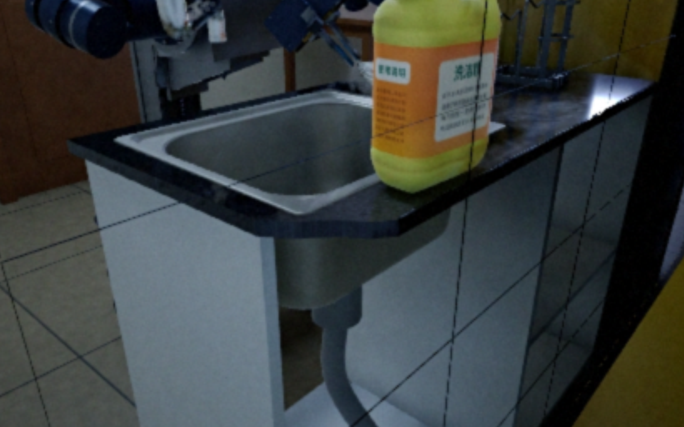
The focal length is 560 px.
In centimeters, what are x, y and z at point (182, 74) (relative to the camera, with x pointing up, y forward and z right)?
(34.1, 138.9, -38.9)

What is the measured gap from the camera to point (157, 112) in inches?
57.94

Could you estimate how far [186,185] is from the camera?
609 mm

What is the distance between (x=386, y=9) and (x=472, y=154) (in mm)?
186

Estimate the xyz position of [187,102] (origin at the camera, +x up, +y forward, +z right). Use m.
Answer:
(0.307, 1.571, -0.427)

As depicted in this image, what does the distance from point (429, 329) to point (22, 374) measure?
113.6 cm

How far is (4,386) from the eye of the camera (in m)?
1.489

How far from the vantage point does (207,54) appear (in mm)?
1226

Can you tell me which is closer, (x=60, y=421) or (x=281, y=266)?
(x=281, y=266)

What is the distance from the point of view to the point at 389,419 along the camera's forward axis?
4.005 ft

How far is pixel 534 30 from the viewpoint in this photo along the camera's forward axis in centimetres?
130.2

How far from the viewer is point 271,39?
54.67 inches

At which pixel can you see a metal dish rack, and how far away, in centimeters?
(563,79), 111.7 centimeters

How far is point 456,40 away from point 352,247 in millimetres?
269

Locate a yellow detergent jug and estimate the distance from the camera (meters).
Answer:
[429,74], 0.520 meters

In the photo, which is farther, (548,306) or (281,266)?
(548,306)

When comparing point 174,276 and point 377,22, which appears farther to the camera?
point 174,276

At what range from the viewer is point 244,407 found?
67.5cm

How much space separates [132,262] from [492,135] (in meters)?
0.524
